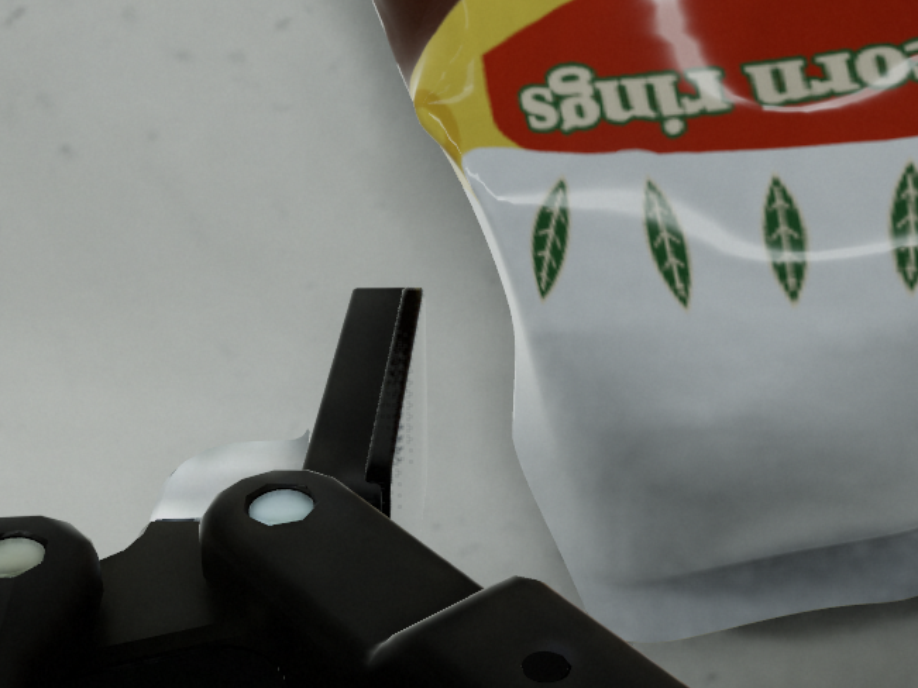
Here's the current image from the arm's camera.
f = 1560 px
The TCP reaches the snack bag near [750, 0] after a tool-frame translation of 0.6 cm to the left, 3.0 cm up and 2.2 cm forward.
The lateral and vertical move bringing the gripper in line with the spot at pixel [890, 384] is 1.0 cm to the right and 1.2 cm down.
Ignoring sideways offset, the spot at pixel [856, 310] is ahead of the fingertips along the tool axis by 0.5 cm.
